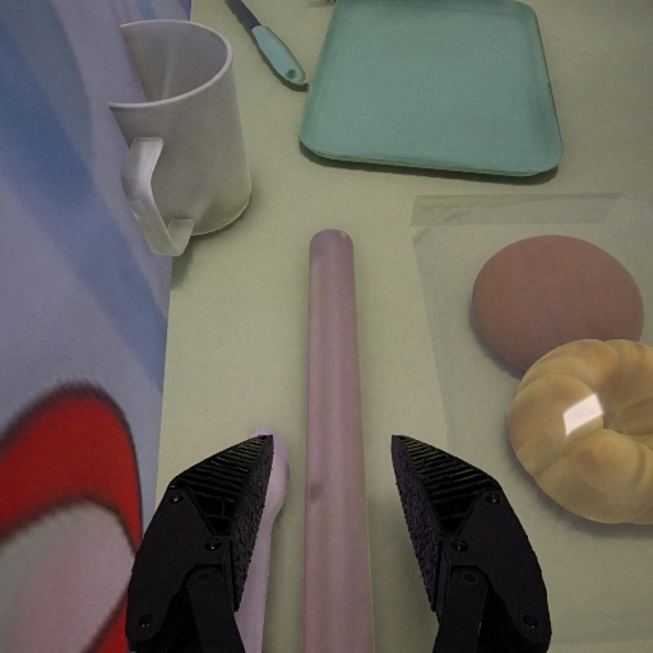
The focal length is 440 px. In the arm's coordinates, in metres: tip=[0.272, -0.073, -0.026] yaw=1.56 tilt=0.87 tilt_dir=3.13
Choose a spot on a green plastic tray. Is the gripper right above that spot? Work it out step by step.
Green plastic tray: pixel (383, 65)
Spot straight below the gripper: (331, 451)
Offset right in the image ≈ 0.056 m
Offset up in the image ≈ 0.403 m
Image right, in the arm's axes = (cos(yaw), sin(yaw)) = (cos(1.56), sin(1.56)) = (0.011, 1.000)
Image up, in the arm's axes = (-sin(yaw), cos(yaw)) = (-1.000, 0.011)
Move = offset right · image right + offset up · image up = 0.056 · (0.011, 1.000) + 0.403 · (-1.000, 0.011) = (-0.402, 0.060) m
Goal = tip + move = (0.272, -0.073) + (-0.402, 0.060) = (-0.130, -0.013) m
Distance to move = √((-0.402)² + 0.060²) = 0.406 m
Lined up (within 0.02 m)? 0.406 ≥ 0.02, so no
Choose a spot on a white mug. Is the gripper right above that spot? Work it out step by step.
White mug: pixel (181, 60)
Spot straight below the gripper: (331, 451)
Offset right in the image ≈ -0.102 m
Offset up in the image ≈ 0.256 m
Image right, in the arm's axes = (cos(yaw), sin(yaw)) = (cos(1.56), sin(1.56)) = (0.011, 1.000)
Image up, in the arm's axes = (-sin(yaw), cos(yaw)) = (-1.000, 0.011)
Move = offset right · image right + offset up · image up = -0.102 · (0.011, 1.000) + 0.256 · (-1.000, 0.011) = (-0.257, -0.099) m
Goal = tip + move = (0.272, -0.073) + (-0.257, -0.099) = (0.015, -0.172) m
Distance to move = √((-0.257)² + (-0.099)²) = 0.275 m
Lined up (within 0.02 m)? 0.275 ≥ 0.02, so no
